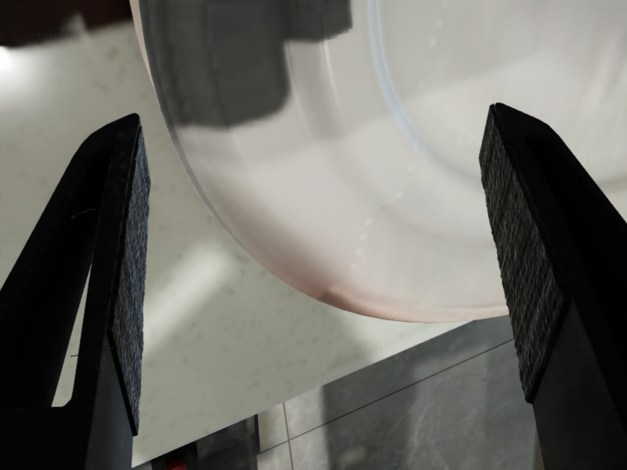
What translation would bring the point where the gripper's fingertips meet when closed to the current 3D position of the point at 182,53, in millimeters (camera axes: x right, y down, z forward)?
(-24, -17, 23)

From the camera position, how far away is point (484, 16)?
16.9cm

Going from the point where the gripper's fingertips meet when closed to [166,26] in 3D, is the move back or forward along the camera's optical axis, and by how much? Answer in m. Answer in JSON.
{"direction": "forward", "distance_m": 0.021}

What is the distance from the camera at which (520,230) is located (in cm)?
10.5

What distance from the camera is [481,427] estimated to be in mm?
1795

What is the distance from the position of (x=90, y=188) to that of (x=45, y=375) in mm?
26

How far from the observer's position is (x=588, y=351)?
3.31 inches

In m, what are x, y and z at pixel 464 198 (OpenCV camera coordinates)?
(0.034, -0.008, 0.186)

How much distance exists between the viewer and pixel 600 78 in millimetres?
193

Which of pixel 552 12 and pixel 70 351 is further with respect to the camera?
pixel 70 351

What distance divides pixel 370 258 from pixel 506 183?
0.08 meters

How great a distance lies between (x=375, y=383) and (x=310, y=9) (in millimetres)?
1460

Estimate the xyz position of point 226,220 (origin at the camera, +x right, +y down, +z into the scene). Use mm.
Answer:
(-18, -3, 170)

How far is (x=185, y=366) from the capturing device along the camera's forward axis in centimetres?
23.8

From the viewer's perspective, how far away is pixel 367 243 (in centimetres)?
18.5

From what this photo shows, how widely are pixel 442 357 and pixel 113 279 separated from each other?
1579 millimetres

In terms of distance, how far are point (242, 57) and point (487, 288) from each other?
3.76 inches

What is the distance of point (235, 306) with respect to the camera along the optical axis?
237 millimetres

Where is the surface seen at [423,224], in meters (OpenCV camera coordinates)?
(0.025, -0.002, 0.186)

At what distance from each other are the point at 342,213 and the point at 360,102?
27mm

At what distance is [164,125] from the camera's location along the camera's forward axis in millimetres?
202

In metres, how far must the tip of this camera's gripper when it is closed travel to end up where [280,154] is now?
0.04

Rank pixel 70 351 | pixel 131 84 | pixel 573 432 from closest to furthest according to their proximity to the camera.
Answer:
pixel 573 432, pixel 131 84, pixel 70 351

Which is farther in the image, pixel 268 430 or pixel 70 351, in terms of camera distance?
pixel 268 430

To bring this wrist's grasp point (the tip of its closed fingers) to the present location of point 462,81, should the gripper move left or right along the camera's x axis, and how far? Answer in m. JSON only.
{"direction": "right", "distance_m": 0.030}

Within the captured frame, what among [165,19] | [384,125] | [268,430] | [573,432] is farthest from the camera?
[268,430]
